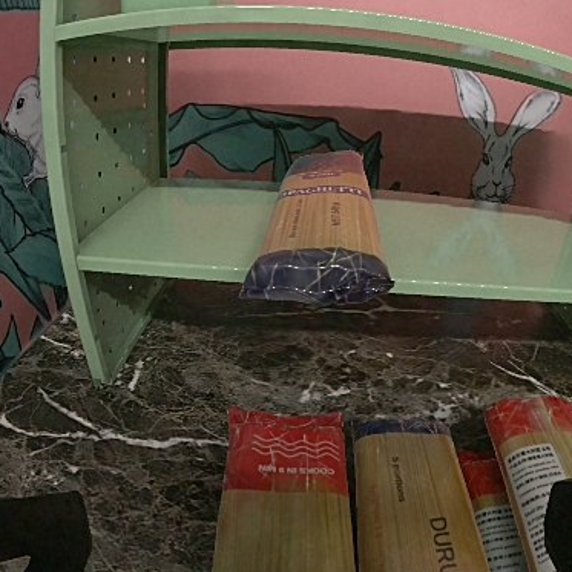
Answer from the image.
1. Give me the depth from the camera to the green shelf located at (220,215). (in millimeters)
Somewhere near 315mm.
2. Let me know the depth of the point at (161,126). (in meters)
I'd estimate 0.383m.
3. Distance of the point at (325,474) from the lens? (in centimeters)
The camera is 21.5cm from the point at (325,474).
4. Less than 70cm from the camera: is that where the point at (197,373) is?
yes
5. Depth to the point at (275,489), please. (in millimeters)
Roughly 205mm.
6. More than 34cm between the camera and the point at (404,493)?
no
